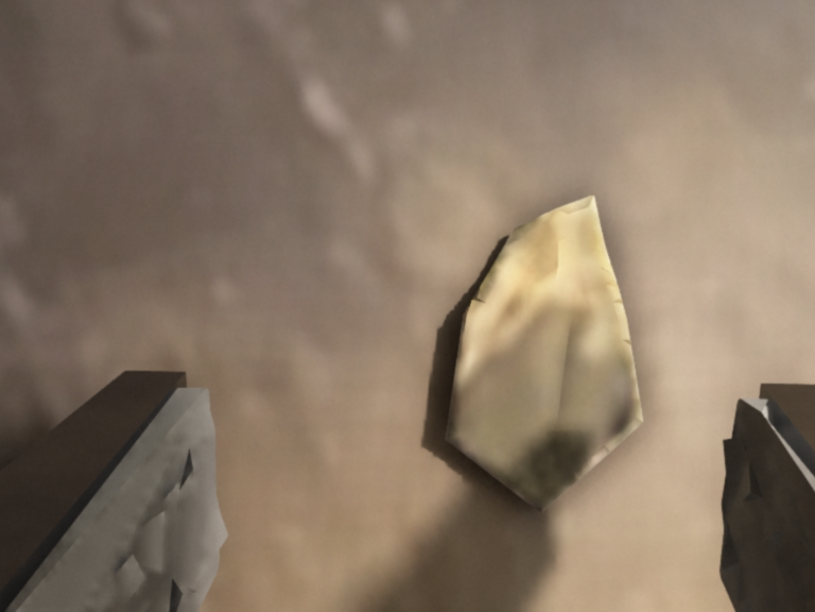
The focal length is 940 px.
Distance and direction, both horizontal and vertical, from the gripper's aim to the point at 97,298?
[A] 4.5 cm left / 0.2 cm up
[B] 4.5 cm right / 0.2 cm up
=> [A] 4.5 cm left / 0.2 cm up
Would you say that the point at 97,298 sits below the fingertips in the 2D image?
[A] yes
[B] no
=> [B] no
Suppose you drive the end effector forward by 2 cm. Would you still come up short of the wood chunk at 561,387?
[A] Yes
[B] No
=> [A] Yes
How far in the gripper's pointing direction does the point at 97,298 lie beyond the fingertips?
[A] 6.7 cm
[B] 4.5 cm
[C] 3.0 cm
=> [B] 4.5 cm
